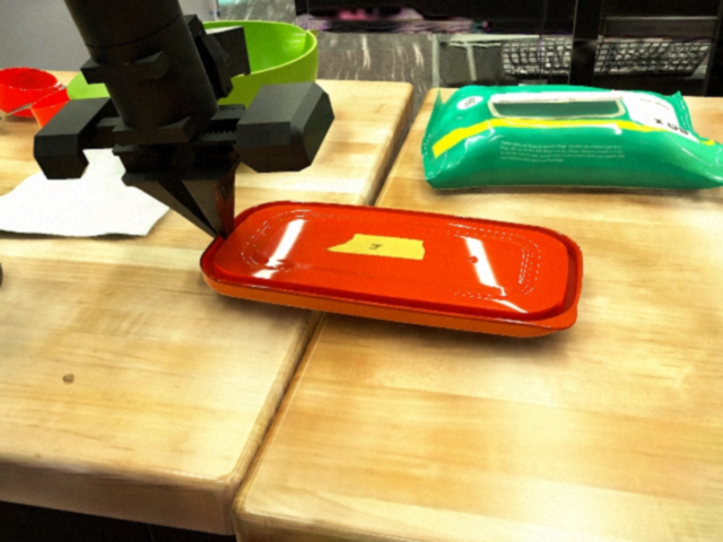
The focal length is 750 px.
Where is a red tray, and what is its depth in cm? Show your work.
Position in the image: (266, 237)
Edge pixels: (211, 241), (581, 287)
Size in pixels = √((581 − 211)² + (287 − 241)²) = 373 px
Real size ≈ 24.6 cm
Distance from the camera = focal length × real size / size in pixels = 750 × 24.6 / 373 = 49.5 cm
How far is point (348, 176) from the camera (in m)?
0.641
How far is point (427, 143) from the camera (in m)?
0.648
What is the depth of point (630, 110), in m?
0.603
